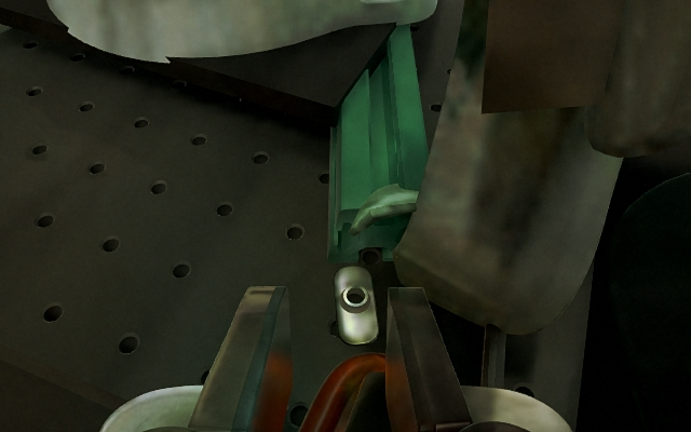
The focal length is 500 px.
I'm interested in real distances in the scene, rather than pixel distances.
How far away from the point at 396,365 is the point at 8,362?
0.416ft

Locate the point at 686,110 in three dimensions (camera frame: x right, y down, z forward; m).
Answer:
(0.014, -0.004, 0.021)

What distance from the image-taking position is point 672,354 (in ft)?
0.468

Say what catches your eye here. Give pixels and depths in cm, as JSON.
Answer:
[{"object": "oblong metal plate", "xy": [360, 333], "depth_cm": 13.6}]

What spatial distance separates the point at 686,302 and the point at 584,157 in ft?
0.295

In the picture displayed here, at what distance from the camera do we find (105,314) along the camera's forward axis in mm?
141

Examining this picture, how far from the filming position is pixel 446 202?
0.362 ft

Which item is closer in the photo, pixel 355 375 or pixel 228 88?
pixel 355 375

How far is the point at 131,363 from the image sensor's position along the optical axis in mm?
132

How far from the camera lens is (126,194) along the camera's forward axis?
0.169 metres

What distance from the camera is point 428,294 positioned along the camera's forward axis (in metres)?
0.132

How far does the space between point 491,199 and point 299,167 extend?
0.286 ft

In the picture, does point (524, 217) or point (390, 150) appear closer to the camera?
point (524, 217)

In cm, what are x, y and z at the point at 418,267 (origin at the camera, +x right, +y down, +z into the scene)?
(1.8, 1.3, 12.5)

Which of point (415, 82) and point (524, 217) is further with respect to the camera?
point (415, 82)

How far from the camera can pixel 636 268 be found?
16.1 centimetres

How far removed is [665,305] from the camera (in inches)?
6.01

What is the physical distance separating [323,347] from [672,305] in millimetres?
107
